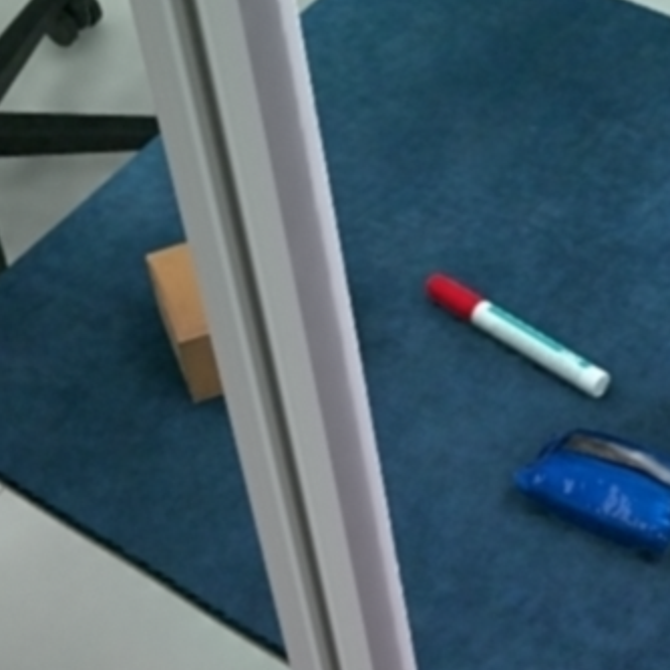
Prompt: What's the 3D distance the blue packet seen at (652, 512) to pixel (600, 240)? Give it in m. Roughly is fine.
Response: 0.3 metres.

Prompt: Do you think the blue packet seen at (652, 512) or pixel (397, 21) is closer to the camera?
Response: The blue packet seen at (652, 512).

Prompt: How far is pixel (23, 304) from where the picture was taken? Give it in m. Roughly is fine.
Response: 1.7 metres.

Prompt: Report the depth value at pixel (600, 240). Give it in m. Roughly is fine.
Response: 1.7 metres.

